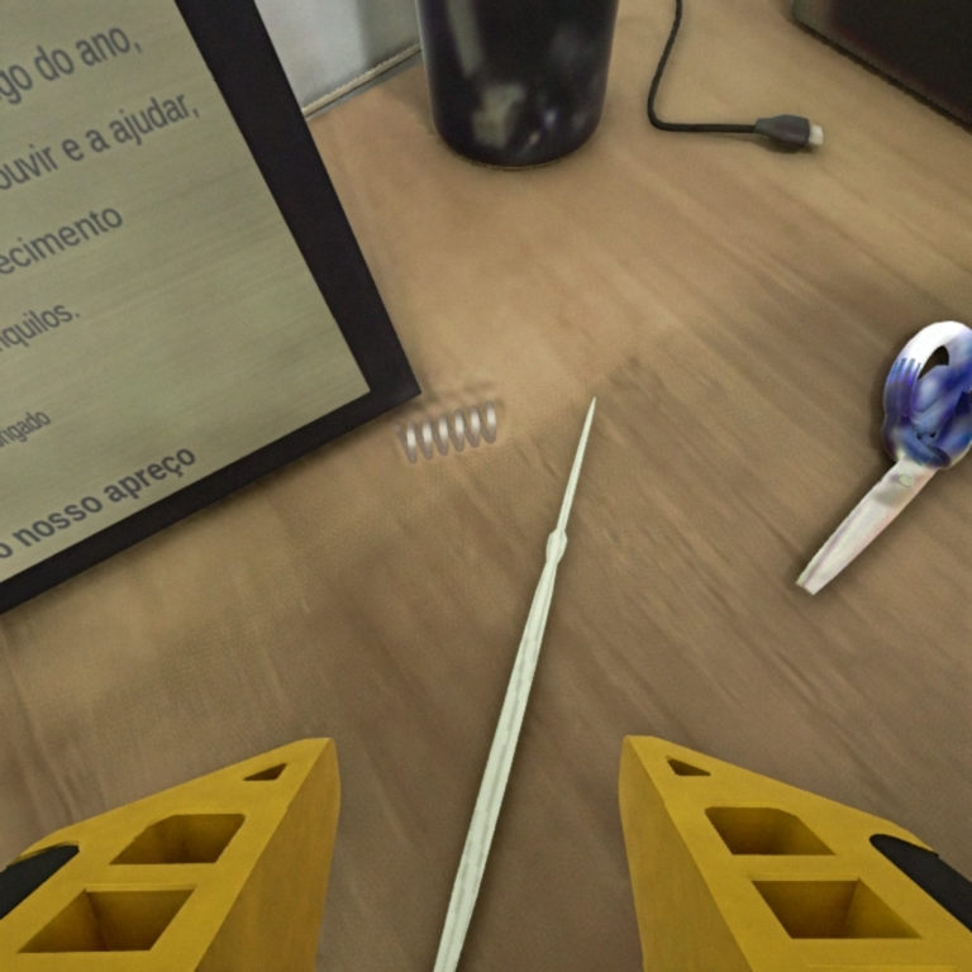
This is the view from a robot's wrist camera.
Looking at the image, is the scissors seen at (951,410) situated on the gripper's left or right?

right

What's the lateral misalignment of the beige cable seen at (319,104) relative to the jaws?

left 8 centimeters

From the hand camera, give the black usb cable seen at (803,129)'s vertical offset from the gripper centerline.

up 13 centimeters

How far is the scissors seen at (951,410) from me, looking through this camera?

18 centimeters

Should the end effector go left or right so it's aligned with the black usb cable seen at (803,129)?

right

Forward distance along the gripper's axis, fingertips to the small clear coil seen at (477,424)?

11 centimeters

